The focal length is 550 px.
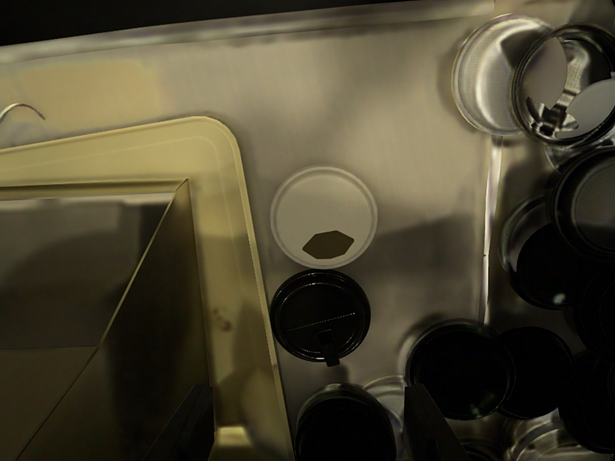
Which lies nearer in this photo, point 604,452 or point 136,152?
point 136,152

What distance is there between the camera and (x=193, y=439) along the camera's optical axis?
0.568 ft

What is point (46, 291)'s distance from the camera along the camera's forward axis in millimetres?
467

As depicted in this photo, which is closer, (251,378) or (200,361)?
(200,361)

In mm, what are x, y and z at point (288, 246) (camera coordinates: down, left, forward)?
(13, 16, 456)

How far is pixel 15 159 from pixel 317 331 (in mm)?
284

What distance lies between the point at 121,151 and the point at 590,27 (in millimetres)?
365

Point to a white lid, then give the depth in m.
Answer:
(323,221), 0.448 m

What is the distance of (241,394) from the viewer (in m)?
0.498

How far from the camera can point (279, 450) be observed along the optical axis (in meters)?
0.515

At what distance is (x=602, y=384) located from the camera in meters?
0.458

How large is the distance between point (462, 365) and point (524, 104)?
218 mm

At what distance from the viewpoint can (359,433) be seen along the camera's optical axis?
463 mm

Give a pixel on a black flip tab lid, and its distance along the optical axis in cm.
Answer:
(301, 304), 47.4 cm

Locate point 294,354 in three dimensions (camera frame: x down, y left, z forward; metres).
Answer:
(0.112, 0.012, 0.493)

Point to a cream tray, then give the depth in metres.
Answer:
(223,276), 0.463 metres

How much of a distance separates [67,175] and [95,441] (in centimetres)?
25.7

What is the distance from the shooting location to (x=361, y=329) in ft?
1.561

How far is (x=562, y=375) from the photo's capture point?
483 mm

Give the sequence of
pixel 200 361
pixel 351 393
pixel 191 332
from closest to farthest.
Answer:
pixel 191 332 → pixel 200 361 → pixel 351 393
